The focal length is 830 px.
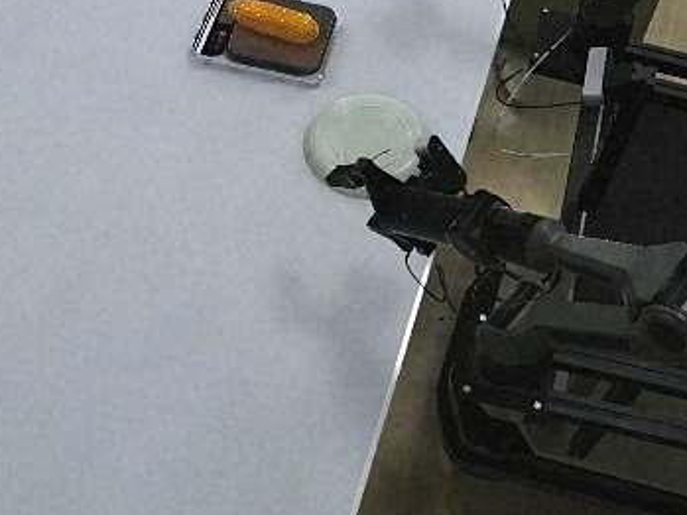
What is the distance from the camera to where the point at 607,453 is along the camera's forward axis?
1.435 metres

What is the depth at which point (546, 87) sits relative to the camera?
2266 mm

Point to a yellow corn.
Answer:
(298, 32)

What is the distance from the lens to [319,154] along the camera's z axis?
1.217 m

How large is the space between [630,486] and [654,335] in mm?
996

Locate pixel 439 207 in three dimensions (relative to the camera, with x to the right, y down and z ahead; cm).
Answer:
(10.6, -5.5, 90.5)

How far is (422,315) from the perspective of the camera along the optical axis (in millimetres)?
1938

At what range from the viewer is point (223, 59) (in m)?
1.305

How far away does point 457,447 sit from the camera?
1.673m

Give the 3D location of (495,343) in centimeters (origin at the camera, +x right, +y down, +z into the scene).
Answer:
(17.5, 9.9, 94.3)

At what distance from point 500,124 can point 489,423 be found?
909mm

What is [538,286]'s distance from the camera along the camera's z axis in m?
0.960

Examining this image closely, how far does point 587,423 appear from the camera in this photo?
1058 millimetres
